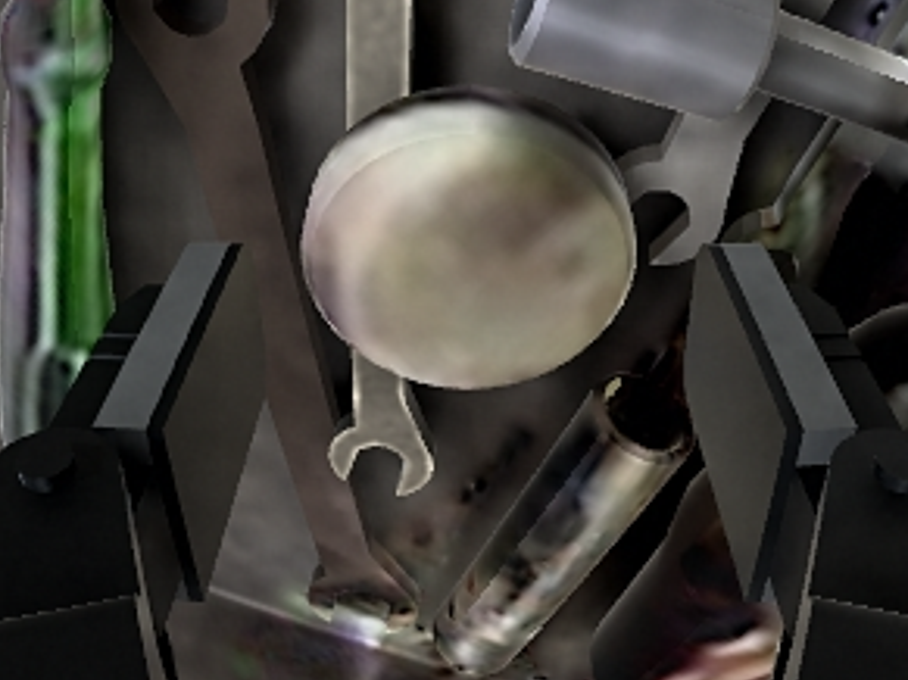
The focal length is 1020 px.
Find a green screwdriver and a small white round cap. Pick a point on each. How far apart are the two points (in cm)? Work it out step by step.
Green screwdriver: pixel (42, 79), depth ~ 11.2 cm
Small white round cap: pixel (482, 219), depth ~ 11.5 cm
Difference across the image ~ 5.5 cm
Depth difference = 11.5 - 11.2 = 0.3 cm
Distance = sqrt(difference across the image**2 + depth difference**2) = sqrt(5.5**2 + 0.3**2) = 5.5 cm
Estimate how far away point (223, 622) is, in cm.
19.9
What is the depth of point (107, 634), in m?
0.056
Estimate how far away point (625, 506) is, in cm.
14.3
